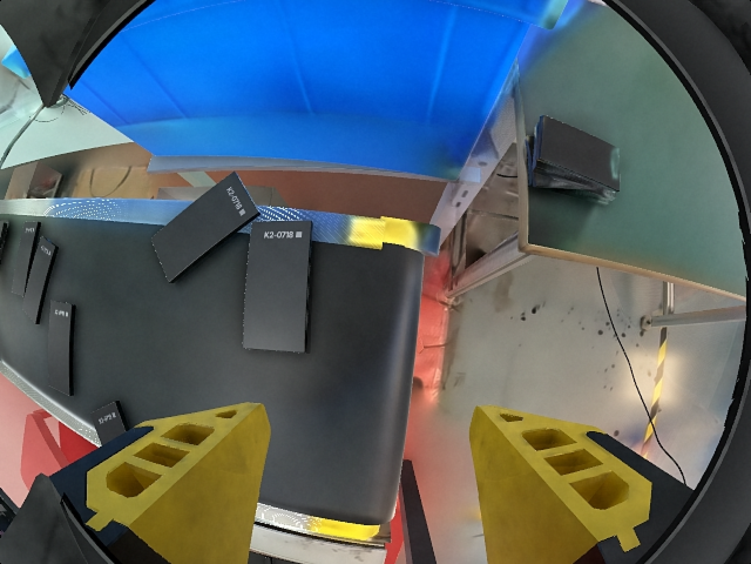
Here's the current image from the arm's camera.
Q1. How far does the arm still need to advance before the fingertips are even with the dark grey slab at pixel (602, 166)?
A1. 17.5 cm.

Q2. How far is the surface at (181, 254) from where the picture was taken?
A2. 21.3 cm.

Q3. The dark grey slab at pixel (602, 166) - right of the hand or not?
A3. Yes.

Q4. Determine the lateral and vertical displacement of the end effector required to align it with the surface at (163, 92) in the gripper's own frame.
A4. 25.1 cm left, then 17.5 cm up.

Q5. You're trying to reach the surface at (446, 115). Move left or right?
A5. Right.

Q6. Please report the left/right offset of the surface at (181, 254) from the gripper.
A6. 14.6 cm left.

Q7. Does the robot need to move its hand up or down, as its camera sees things, to point at the dark grey slab at pixel (602, 166)?
A7. Up.

